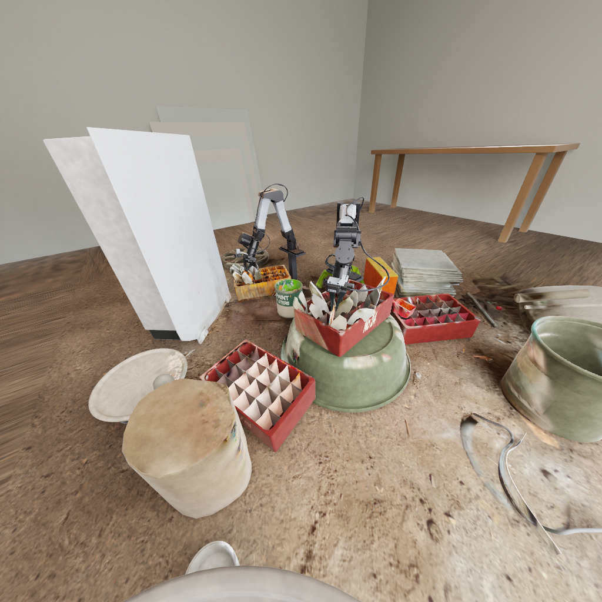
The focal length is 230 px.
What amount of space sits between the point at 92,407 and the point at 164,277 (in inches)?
20.15

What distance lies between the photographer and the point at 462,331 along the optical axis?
1.125 meters

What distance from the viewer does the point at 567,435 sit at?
0.755 meters

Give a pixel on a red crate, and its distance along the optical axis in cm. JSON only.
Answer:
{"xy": [257, 384], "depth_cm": 87.6}

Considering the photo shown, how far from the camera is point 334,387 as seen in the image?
33.52 inches

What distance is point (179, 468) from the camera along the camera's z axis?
1.621ft

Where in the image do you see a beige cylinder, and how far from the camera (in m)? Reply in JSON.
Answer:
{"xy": [185, 469], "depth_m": 0.494}

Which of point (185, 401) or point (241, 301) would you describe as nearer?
point (185, 401)

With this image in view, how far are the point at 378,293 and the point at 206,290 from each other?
883mm

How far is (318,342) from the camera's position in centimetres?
89.5

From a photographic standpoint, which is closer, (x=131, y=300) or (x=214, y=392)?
(x=214, y=392)

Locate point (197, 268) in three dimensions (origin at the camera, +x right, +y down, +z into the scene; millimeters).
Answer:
(-515, -163, 1157)

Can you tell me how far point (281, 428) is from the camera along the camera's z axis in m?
0.731

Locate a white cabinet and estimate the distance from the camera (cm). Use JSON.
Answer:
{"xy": [153, 212], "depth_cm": 85.5}

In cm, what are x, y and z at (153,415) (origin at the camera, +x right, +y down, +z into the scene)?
(-38.0, 29.6, 59.6)

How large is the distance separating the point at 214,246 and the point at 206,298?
1.044ft

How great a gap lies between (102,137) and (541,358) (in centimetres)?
148.4

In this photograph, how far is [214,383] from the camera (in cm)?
67.3

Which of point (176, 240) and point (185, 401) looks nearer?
point (185, 401)

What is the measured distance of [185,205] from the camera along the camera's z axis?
1.048 metres
